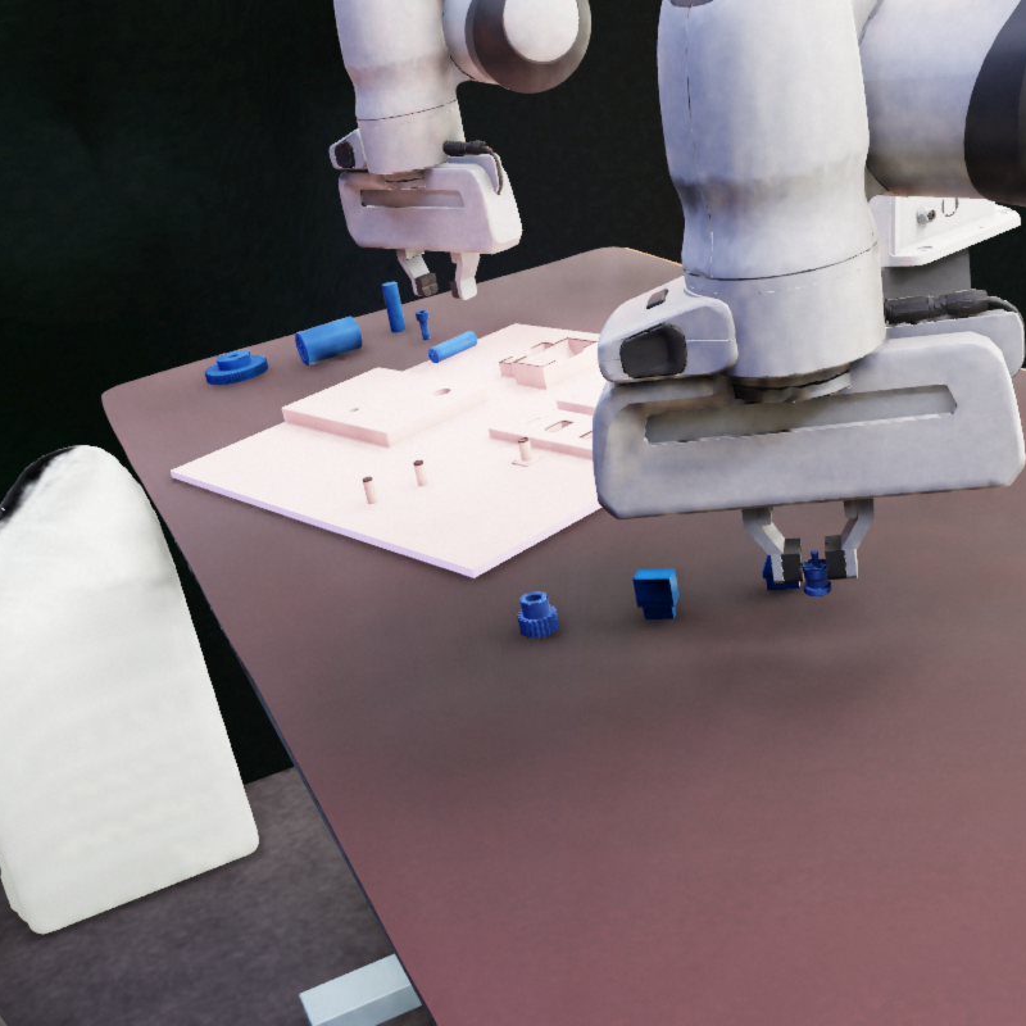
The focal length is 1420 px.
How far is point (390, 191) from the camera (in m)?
1.26
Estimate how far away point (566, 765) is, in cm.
66.9
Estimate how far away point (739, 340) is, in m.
0.63
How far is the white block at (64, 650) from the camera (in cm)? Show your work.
Real size ~ 63.1 cm
Edges: (13, 484), (141, 896)
Size in pixels = sqrt((141 - 13)**2 + (896 - 484)**2) = 431 px
Distance = focal length * real size / size in pixels = 1420 * 63.1 / 431 = 207.9 cm
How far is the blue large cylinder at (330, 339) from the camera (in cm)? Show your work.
Real size ~ 6.4 cm
Edges: (297, 350), (360, 331)
Size in pixels = sqrt((360 - 297)**2 + (350 - 331)**2) = 66 px
Distance = focal length * real size / size in pixels = 1420 * 6.4 / 66 = 137.7 cm
